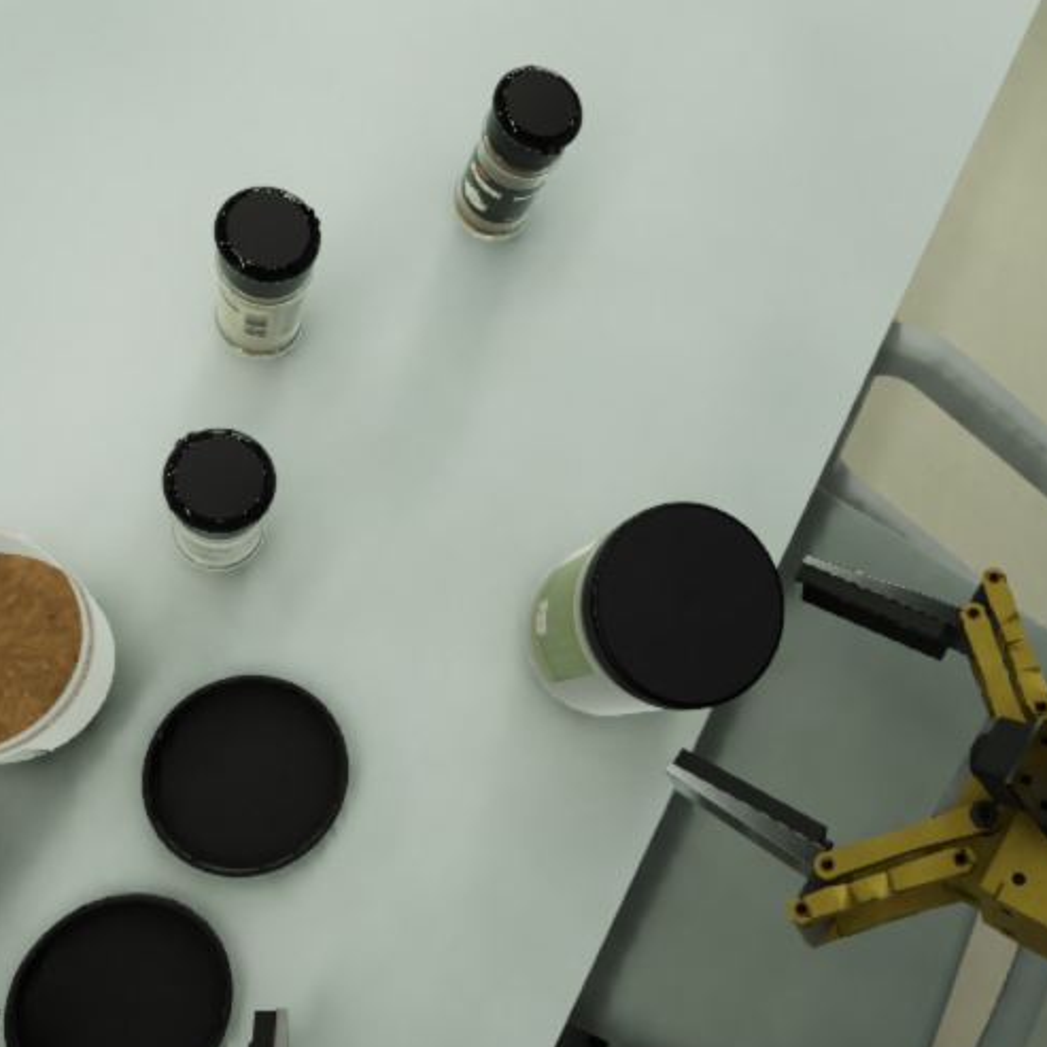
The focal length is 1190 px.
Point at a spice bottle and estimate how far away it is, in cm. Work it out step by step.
Location: (260, 319)
Edge pixels: (216, 302), (301, 313)
Span in pixels = sqrt((301 - 216)^2 + (313 - 302)^2) = 86 px
Physical span: about 3.6 cm
Distance = focal length * physical span / span in pixels = 1190 * 3.6 / 86 = 49.8 cm
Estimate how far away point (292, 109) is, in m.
0.602
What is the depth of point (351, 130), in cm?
61.1
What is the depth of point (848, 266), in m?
0.694
